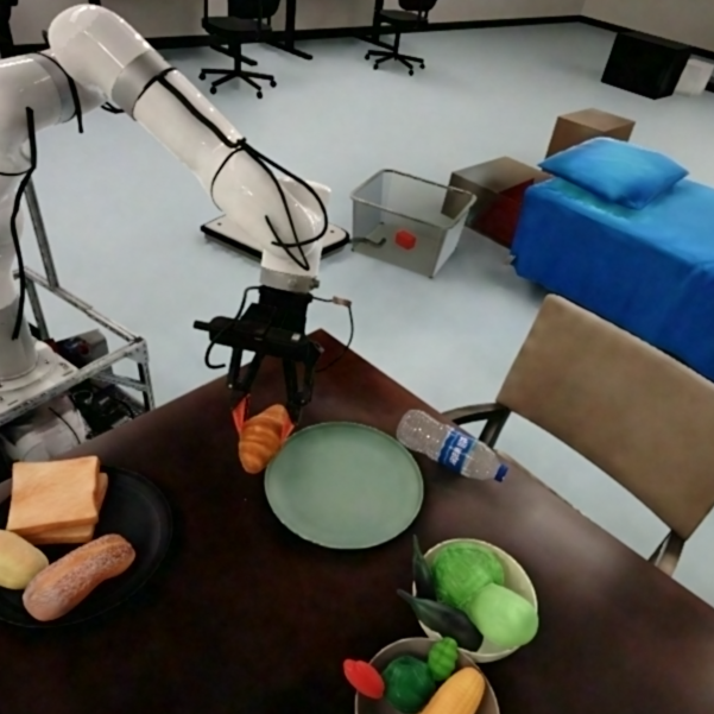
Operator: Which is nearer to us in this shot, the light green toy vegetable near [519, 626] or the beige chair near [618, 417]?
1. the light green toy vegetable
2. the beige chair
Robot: 1
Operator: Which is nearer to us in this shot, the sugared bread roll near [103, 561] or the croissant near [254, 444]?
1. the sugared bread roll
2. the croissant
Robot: 1
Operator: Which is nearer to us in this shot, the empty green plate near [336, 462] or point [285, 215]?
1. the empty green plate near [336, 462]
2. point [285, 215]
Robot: 2
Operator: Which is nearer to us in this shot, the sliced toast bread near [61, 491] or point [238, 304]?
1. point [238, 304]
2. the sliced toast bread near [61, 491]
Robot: 2
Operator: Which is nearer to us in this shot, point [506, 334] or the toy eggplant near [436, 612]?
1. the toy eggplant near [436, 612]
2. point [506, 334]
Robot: 1
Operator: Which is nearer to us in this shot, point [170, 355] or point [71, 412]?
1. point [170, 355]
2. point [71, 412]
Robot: 2
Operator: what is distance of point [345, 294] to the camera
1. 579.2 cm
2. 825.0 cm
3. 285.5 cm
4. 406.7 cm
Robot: 3
